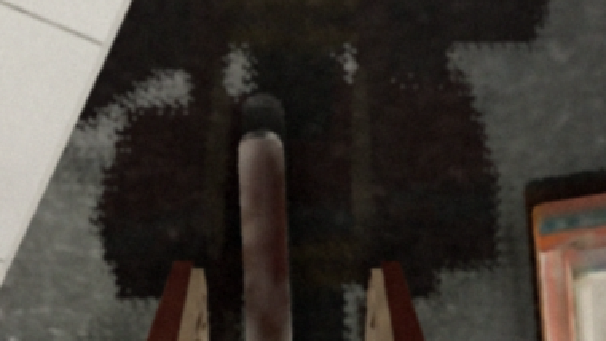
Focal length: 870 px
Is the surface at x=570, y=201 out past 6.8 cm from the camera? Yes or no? yes
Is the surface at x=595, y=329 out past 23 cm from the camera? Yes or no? no
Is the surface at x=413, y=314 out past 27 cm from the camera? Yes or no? no
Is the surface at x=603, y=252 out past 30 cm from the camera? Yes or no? no
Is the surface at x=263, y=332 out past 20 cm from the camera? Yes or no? no
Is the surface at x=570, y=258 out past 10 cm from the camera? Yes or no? yes
